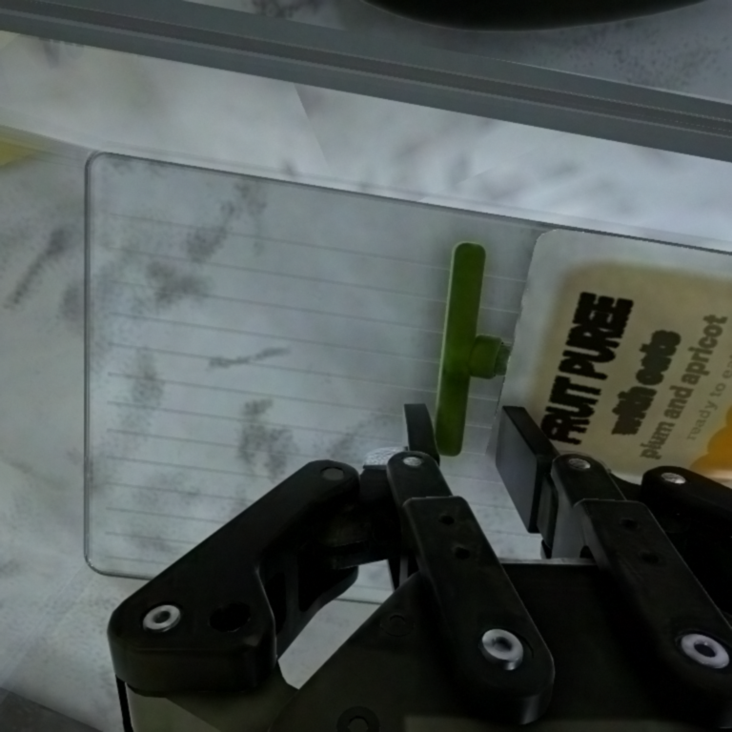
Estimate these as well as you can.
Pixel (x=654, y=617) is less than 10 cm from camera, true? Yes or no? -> yes
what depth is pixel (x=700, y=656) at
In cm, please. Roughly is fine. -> 6 cm
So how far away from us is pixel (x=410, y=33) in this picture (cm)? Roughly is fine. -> 14 cm
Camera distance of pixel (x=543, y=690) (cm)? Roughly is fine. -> 6 cm
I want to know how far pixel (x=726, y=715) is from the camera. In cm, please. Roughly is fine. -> 6 cm
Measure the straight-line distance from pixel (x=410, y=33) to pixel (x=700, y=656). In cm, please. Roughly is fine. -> 15 cm
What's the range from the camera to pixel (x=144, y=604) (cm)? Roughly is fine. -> 8 cm
